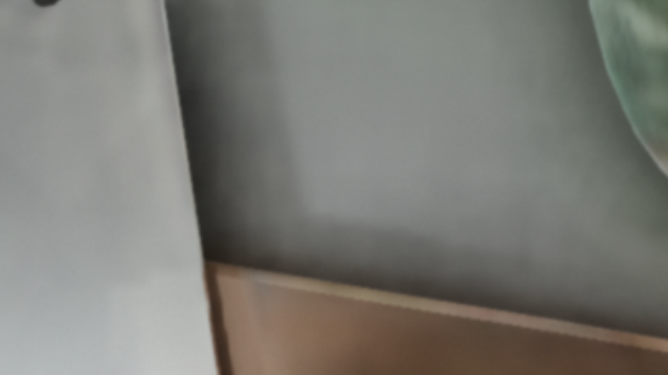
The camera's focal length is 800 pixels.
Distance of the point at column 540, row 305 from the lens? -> Roughly 141 mm from the viewpoint.
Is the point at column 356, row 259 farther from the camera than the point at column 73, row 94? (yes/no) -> yes
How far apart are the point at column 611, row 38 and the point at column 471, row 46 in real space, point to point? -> Best guess: 36 mm.
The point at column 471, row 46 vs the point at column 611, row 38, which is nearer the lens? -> The closer one is the point at column 611, row 38.
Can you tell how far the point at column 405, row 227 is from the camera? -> About 144 mm from the camera.
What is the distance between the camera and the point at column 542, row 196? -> That's 144 mm.
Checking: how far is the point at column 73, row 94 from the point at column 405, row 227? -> About 60 mm apart.
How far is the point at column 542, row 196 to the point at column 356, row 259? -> About 36 mm apart.
